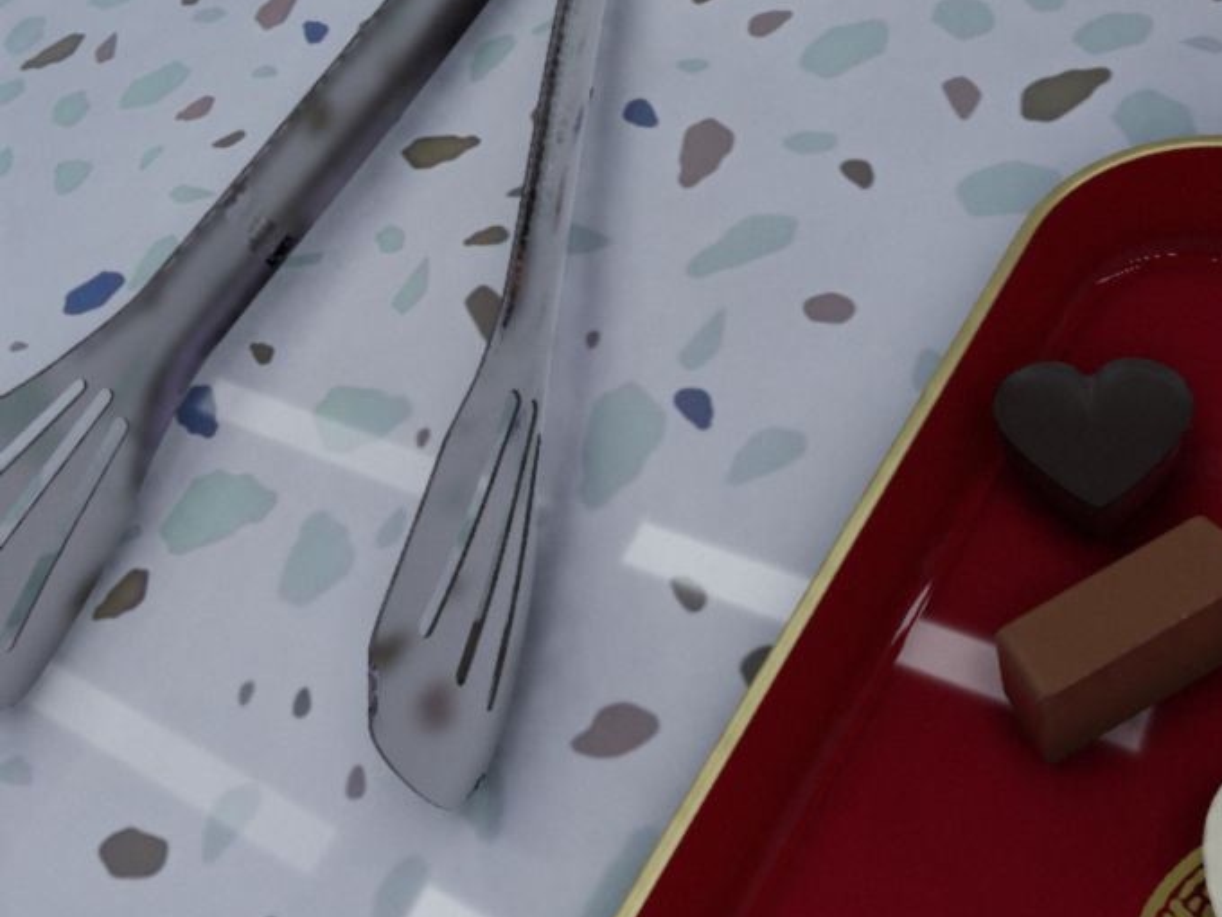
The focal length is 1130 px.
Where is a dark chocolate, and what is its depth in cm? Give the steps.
Location: (1127, 441)
Endpoints: (1025, 488), (1152, 361)
Size in the image = sqrt((1152 - 1025)**2 + (488 - 361)**2) = 180 px
Physical size ~ 2.7 cm
Depth = focal length * physical size / size in the image = 1130 * 2.7 / 180 = 16.9 cm
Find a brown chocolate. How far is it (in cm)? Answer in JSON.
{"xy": [1059, 655], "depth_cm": 14.4}
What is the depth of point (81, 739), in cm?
20.2
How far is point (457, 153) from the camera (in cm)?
26.4
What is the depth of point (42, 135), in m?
0.312
